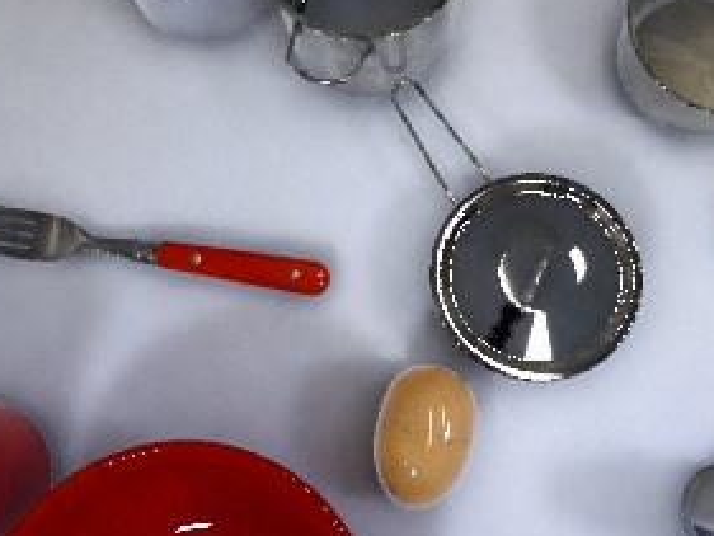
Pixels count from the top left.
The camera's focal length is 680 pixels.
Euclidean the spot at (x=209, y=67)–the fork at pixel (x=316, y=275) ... 13.6 cm.
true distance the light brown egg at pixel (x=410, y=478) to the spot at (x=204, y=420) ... 11.2 cm.
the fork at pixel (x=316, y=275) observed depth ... 33.6 cm.
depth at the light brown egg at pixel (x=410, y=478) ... 28.6 cm.
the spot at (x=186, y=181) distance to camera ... 36.7 cm.
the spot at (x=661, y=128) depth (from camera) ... 35.0 cm.
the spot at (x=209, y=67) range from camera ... 38.0 cm.
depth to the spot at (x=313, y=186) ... 36.1 cm.
